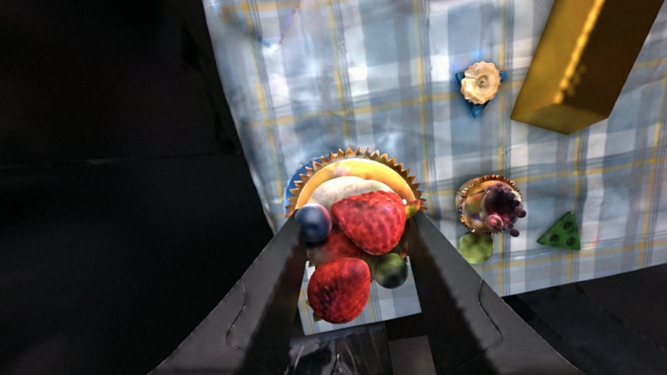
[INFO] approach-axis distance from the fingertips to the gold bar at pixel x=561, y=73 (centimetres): 17.2
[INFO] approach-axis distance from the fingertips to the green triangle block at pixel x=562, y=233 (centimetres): 11.1
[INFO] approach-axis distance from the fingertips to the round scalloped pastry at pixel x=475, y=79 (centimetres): 19.5
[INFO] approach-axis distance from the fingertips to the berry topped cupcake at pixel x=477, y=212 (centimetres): 10.1
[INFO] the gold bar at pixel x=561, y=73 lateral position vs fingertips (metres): right 0.197
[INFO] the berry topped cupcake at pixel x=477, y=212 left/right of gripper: right
